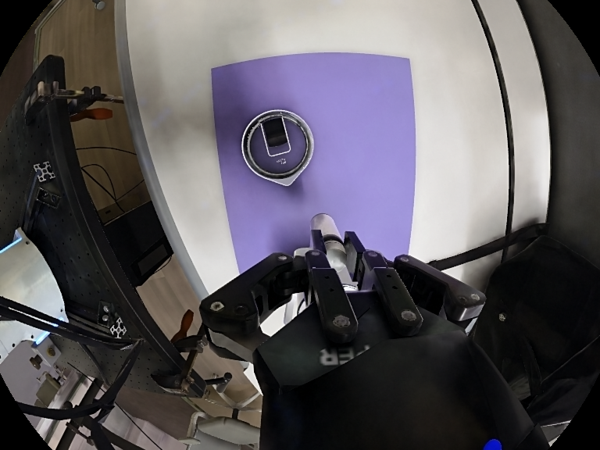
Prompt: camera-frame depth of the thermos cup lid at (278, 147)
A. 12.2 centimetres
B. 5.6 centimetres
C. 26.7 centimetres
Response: C

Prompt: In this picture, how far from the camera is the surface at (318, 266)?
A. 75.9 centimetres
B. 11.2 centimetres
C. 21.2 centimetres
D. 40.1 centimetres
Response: B

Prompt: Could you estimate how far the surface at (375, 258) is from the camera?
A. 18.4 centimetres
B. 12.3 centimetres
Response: B

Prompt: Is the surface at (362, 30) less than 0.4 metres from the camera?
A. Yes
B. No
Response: A

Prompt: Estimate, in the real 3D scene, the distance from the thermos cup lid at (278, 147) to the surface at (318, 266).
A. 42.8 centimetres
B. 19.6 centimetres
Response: B

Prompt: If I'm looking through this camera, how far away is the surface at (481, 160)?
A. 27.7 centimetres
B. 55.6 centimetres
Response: A

